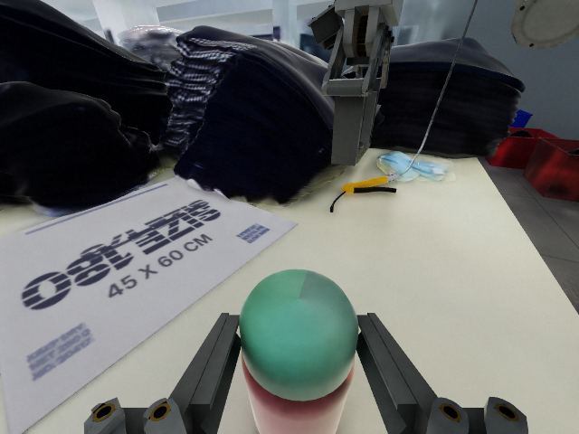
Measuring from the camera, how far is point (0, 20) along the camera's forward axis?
0.520 m

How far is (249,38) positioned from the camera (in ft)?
1.883

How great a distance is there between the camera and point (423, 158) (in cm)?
83.1

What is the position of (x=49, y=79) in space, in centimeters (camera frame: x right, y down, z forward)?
(-61.0, -35.0, 57.0)

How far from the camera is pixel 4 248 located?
0.419 m

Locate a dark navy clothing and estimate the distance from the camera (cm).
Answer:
[313,71], 70.8 cm

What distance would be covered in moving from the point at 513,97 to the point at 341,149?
1018mm

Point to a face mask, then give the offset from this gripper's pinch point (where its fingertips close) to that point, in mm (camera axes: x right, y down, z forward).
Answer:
(388,165), offset (321, -241, 588)

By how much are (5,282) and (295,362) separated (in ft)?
1.662

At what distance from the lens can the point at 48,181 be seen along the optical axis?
507 mm

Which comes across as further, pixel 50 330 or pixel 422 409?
pixel 50 330

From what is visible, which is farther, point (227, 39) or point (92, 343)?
point (227, 39)

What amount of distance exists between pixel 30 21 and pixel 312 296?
98.4 centimetres

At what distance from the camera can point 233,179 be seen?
1.854 ft

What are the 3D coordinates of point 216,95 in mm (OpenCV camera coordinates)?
(-168, -281, 519)

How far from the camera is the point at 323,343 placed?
0.369 feet

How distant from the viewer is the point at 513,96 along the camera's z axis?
790 mm

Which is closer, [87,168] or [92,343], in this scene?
[92,343]

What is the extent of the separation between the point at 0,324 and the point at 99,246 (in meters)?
0.156
